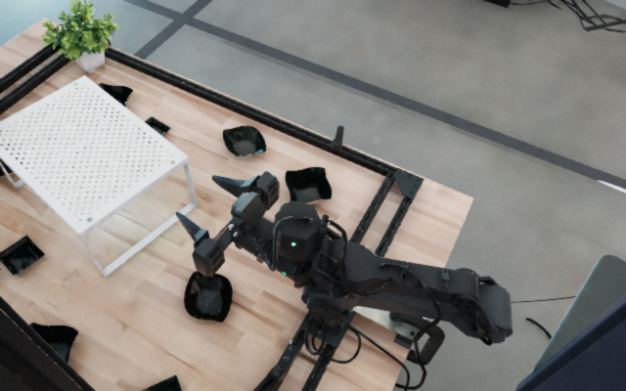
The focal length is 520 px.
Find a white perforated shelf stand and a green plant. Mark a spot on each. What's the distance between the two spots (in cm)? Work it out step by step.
White perforated shelf stand: pixel (129, 196), depth ≈ 88.5 cm
Green plant: pixel (85, 37), depth ≈ 119.7 cm
Difference across the image ≈ 42.3 cm
Depth difference = 119.7 - 88.5 = 31.2 cm
Straight-line distance = sqrt(difference across the image^2 + depth difference^2) = sqrt(42.3^2 + 31.2^2) = 52.6 cm
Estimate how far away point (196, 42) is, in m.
2.59
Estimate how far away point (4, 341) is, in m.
0.20
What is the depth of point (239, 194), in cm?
82.5
